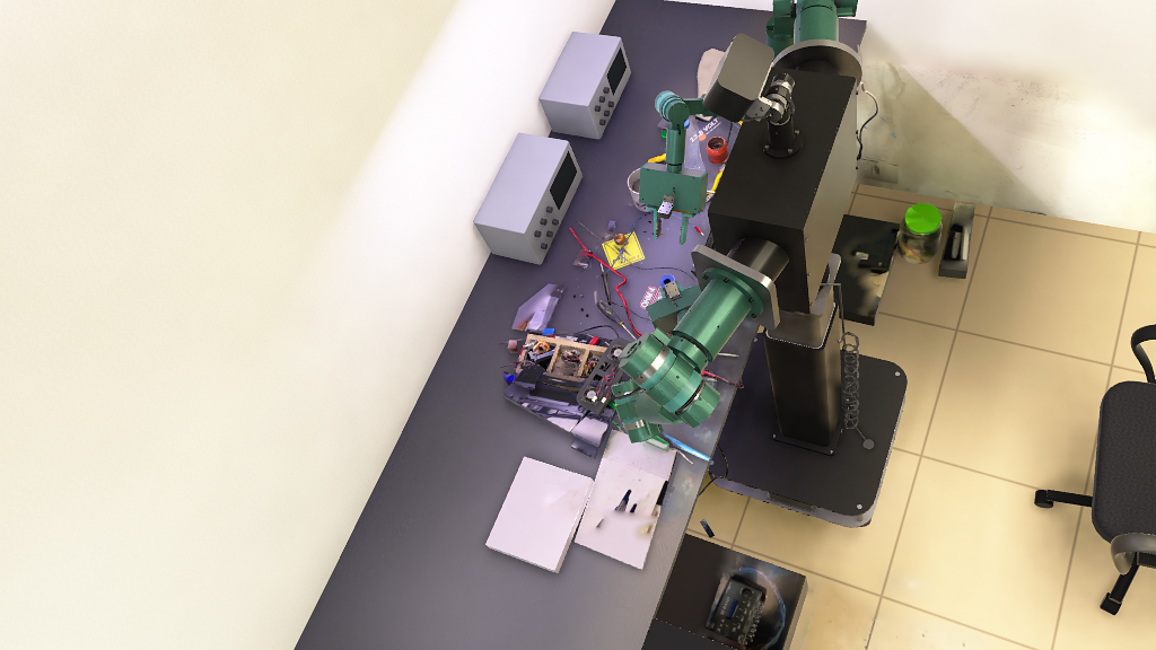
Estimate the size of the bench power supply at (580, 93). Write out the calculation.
Physical size ≈ 30.5 cm
Edges: (562, 132), (608, 36)
Apparent size = √((608 - 562)² + (132 - 36)²) = 106 px
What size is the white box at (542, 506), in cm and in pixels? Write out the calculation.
Physical size ≈ 23.2 cm
Edges: (521, 559), (558, 467)
Apparent size = √((558 - 521)² + (559 - 467)²) = 99 px
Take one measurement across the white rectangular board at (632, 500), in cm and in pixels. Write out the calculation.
Physical size ≈ 17.1 cm
Edges: (592, 487), (660, 510)
Apparent size = √((660 - 592)² + (510 - 487)²) = 72 px
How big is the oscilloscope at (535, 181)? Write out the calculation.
Physical size ≈ 35.5 cm
Edges: (501, 256), (556, 138)
Apparent size = √((556 - 501)² + (256 - 138)²) = 130 px
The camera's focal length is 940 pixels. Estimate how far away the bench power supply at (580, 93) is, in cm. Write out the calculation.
Distance from the camera = focal length × physical size / apparent size = 940 × 30.5 / 106 = 270.5 cm
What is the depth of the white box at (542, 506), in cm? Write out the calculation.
Distance from the camera = focal length × physical size / apparent size = 940 × 23.2 / 99 = 220.3 cm
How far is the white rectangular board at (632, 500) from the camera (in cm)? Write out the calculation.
Distance from the camera = focal length × physical size / apparent size = 940 × 17.1 / 72 = 223.3 cm
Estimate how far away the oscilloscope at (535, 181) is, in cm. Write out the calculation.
Distance from the camera = focal length × physical size / apparent size = 940 × 35.5 / 130 = 256.7 cm
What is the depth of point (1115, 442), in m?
2.313
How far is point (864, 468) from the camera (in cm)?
250.9
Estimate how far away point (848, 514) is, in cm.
246.4
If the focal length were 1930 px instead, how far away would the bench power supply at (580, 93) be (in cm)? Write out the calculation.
Distance from the camera = focal length × physical size / apparent size = 1930 × 30.5 / 106 = 555.3 cm
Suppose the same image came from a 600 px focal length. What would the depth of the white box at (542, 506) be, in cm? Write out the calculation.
Distance from the camera = focal length × physical size / apparent size = 600 × 23.2 / 99 = 140.6 cm
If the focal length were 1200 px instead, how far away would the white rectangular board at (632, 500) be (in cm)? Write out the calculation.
Distance from the camera = focal length × physical size / apparent size = 1200 × 17.1 / 72 = 285.0 cm
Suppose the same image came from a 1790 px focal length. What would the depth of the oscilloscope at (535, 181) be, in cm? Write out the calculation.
Distance from the camera = focal length × physical size / apparent size = 1790 × 35.5 / 130 = 488.8 cm
